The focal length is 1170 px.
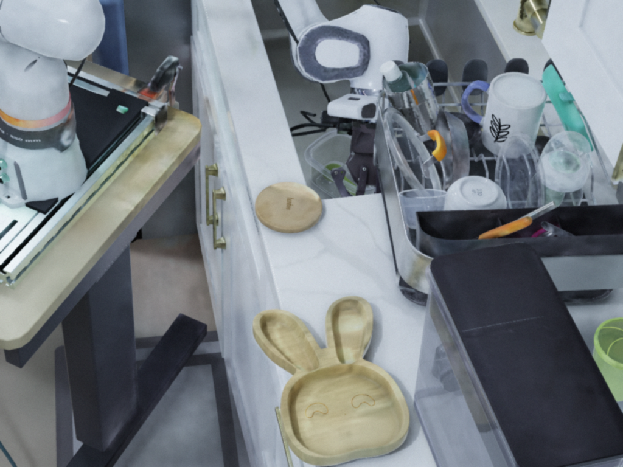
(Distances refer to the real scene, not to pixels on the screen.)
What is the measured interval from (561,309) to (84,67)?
120.8 centimetres

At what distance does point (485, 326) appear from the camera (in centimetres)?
122.4

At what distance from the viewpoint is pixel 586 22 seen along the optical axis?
49.83 inches

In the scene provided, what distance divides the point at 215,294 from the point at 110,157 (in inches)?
24.49

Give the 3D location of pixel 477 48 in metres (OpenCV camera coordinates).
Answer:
(0.302, -0.338, 2.130)

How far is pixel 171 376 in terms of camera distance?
2.498 metres

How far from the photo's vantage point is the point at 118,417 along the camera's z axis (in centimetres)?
235.6

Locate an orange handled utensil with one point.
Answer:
(526,222)

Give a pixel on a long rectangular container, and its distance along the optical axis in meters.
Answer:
(519, 332), 1.219 meters

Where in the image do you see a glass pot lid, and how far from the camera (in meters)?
[412,148], 1.593 meters

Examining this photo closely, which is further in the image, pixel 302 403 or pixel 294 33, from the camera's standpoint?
pixel 294 33

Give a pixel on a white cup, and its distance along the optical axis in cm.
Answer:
[504, 110], 164.6 cm

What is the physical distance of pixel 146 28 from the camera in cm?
243.7

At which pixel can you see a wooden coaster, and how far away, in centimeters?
[275, 212], 167.5 centimeters

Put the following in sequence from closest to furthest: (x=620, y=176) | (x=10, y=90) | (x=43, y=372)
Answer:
(x=620, y=176) < (x=10, y=90) < (x=43, y=372)

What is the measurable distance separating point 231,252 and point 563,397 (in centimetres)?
108.4

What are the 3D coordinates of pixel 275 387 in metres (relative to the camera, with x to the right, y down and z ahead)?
(-0.053, 0.231, 1.753)

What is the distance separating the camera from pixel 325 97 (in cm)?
224.5

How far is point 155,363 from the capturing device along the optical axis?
2.514 meters

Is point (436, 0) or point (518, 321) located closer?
point (518, 321)

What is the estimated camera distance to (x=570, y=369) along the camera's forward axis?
1.189 metres

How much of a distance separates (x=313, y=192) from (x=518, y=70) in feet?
1.171
